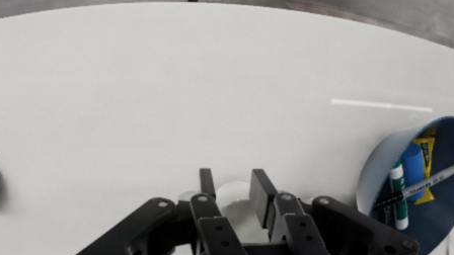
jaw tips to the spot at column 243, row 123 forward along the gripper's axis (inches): 2.9
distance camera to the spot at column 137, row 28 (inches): 8.5
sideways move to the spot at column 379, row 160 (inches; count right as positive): +5.9
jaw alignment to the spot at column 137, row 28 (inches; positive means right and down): -2.7, -4.1
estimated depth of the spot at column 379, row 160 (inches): 8.3
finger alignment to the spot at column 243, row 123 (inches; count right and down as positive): +0.9, -0.8
